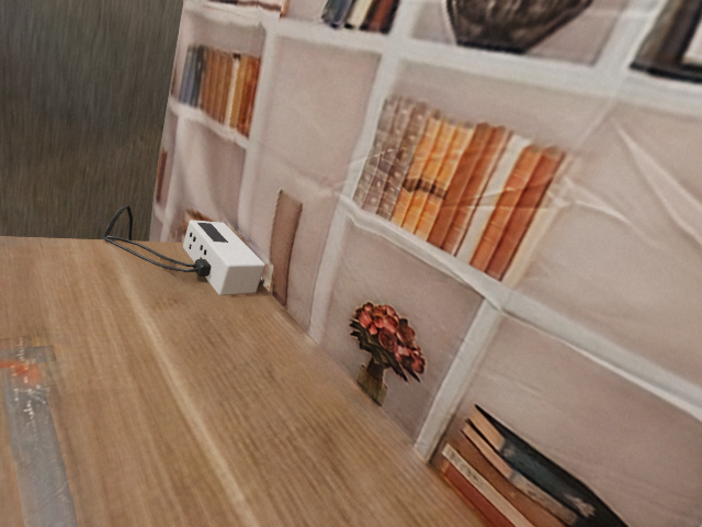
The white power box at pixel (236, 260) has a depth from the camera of 47.8 centimetres.
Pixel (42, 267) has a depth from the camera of 40.0 centimetres.
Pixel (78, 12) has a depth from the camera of 124.1 centimetres.
